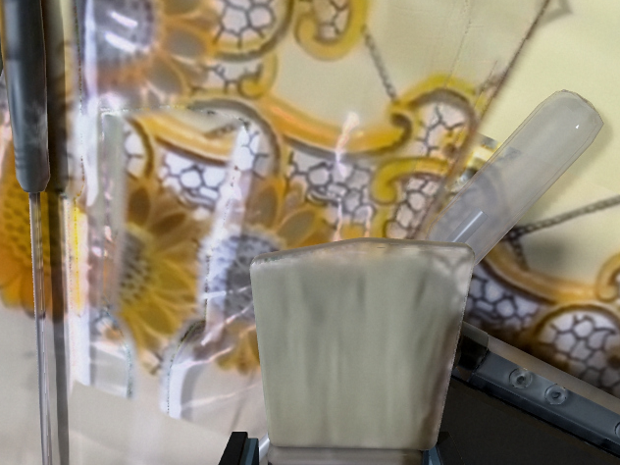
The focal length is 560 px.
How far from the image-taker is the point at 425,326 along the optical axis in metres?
0.13

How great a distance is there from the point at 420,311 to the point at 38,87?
0.504 feet

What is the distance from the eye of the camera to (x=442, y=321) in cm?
13.2

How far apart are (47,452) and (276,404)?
14.4 centimetres

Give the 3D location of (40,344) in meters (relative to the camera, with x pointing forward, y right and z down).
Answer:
(0.221, -0.104, 0.044)

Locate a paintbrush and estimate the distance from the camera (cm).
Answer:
[341,404], 13.7 cm

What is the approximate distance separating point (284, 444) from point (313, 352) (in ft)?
0.08

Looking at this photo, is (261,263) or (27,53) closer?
(261,263)

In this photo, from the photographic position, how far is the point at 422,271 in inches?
5.13

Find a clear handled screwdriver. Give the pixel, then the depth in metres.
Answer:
(484, 197), 0.189 metres

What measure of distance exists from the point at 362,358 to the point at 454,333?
23 mm

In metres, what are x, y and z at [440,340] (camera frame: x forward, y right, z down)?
(0.133, 0.031, 0.026)

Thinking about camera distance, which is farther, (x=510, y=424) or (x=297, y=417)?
(x=510, y=424)

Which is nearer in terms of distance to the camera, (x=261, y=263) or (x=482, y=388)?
(x=261, y=263)

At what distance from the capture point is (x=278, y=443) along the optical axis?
140 mm

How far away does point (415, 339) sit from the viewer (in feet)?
0.44

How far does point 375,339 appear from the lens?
0.439 ft

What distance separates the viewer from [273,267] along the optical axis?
13.2cm

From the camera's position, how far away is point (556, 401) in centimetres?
19.7
